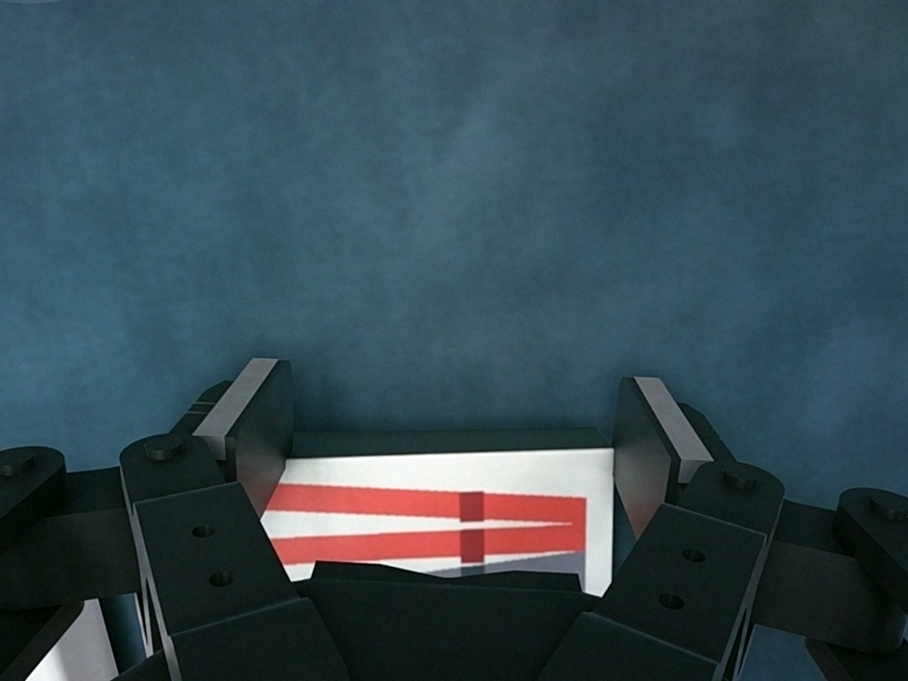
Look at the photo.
- To center the point at (711, 230) on the gripper's axis, what sideways and vertical motion is required (millimeters)?
- Right: 54 millimetres and up: 34 millimetres
- What is the depth gap between the gripper fingertips and the point at (880, 123), along the approach direction only (millimeters)?
- 22 millimetres
- How far past the fingertips, in the pointing direction, is the point at (711, 230) (millimeters)?
- 19 millimetres
- I need to line up with the point at (880, 123). How far sideways (millimeters)?
- Right: 87 millimetres
- How much should the end effector move right or left, up or down, and forward or back to get to the point at (656, 67) (millimeters)?
- Right: 41 millimetres, up: 66 millimetres and forward: 23 millimetres
- Vertically, in the tool's frame, how far is it from the tool tip's line to the point at (880, 123) (millimeters)?
- Up: 55 millimetres
